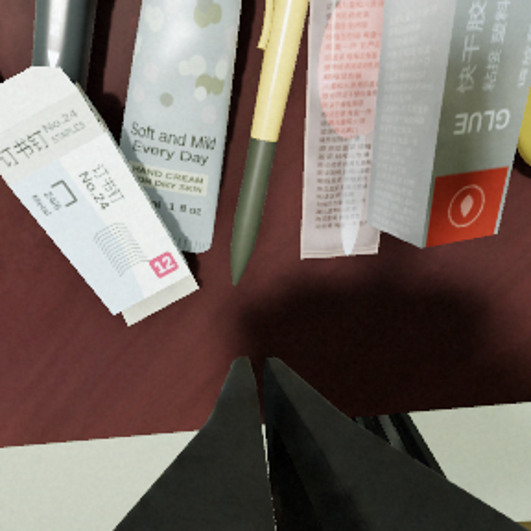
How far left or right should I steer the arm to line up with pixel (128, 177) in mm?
The left/right displacement of pixel (128, 177) relative to the tool tip is 37 millimeters left.

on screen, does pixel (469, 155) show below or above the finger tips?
Pixel (469, 155) appears above the finger tips in the image.

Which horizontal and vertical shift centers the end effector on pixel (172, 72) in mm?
The alignment correction needed for pixel (172, 72) in the gripper's frame is 22 millimeters left and 68 millimeters up.

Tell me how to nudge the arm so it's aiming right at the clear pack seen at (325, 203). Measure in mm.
Centering the claw on the clear pack means moving it 29 millimeters right and 27 millimeters up.

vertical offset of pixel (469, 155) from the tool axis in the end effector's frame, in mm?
For the arm to point straight at pixel (469, 155), its up/down shift in gripper coordinates is 47 millimeters up.

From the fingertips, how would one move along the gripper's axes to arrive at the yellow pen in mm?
Seen from the gripper's frame, the fingertips reach the yellow pen by moving 13 millimeters right, 81 millimeters up and 62 millimeters forward.

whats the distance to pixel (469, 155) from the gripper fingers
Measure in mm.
From the end effector fingertips to pixel (469, 155) it is 85 millimeters.

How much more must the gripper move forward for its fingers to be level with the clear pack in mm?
Along the tool axis, the clear pack sits beyond the tool tip by 60 millimeters.

